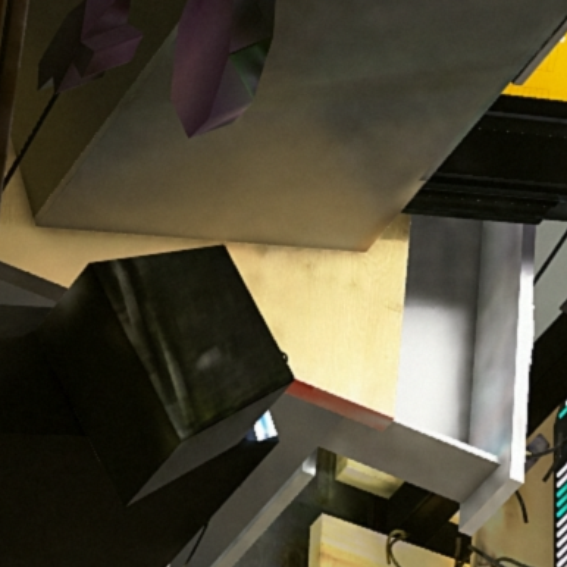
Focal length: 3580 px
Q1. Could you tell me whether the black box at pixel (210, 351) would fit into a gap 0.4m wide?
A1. Yes

